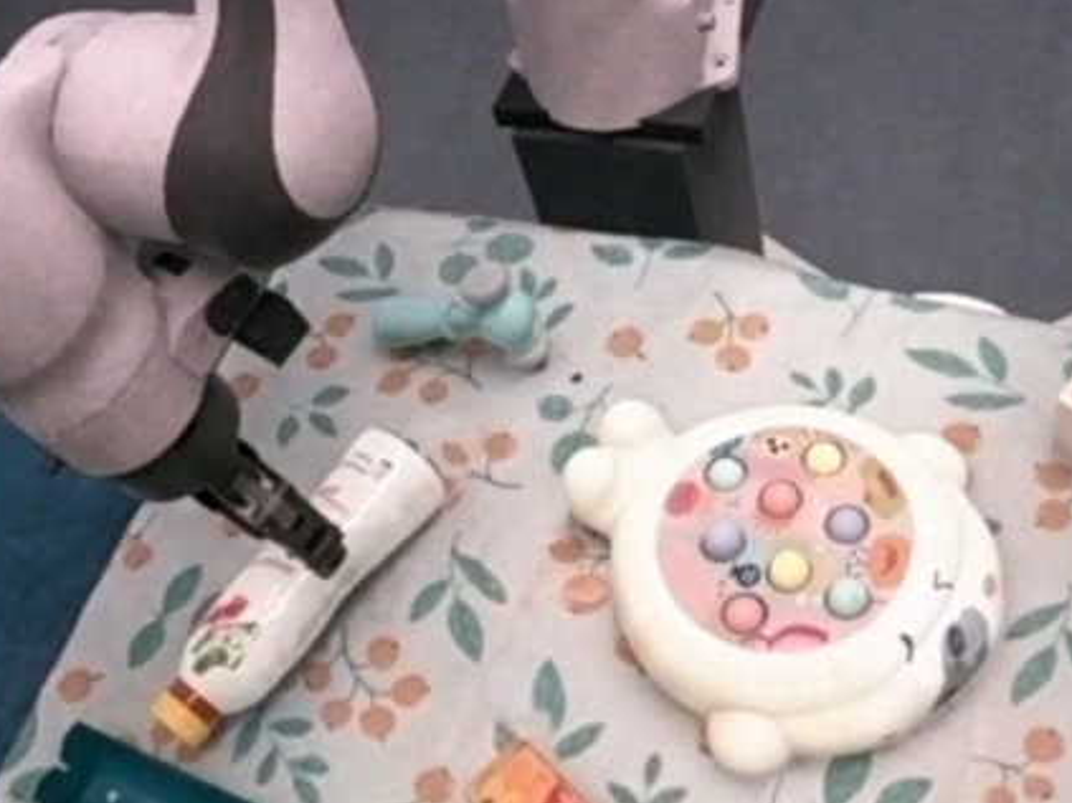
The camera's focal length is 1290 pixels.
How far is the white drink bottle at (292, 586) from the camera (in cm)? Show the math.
Real span ≈ 20.3 cm
Edges: (183, 706), (417, 451)
Span in the image = sqrt((417 - 183)^2 + (706 - 451)^2) = 346 px
Depth = focal length * real span / span in the image = 1290 * 20.3 / 346 = 75.7 cm
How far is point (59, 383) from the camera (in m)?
0.51
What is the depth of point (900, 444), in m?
0.69
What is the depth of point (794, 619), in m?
0.65
